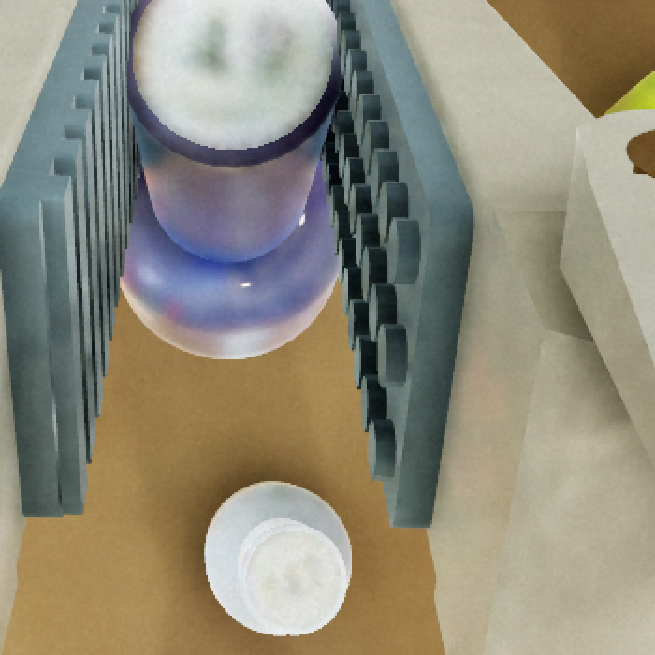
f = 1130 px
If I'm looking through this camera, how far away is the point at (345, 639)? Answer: ~25.2 centimetres.
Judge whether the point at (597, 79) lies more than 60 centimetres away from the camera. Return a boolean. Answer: False
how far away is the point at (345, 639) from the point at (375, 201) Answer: ~20.5 centimetres.
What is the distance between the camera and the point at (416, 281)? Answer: ~5.4 centimetres.
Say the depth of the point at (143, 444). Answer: ~25.2 centimetres.
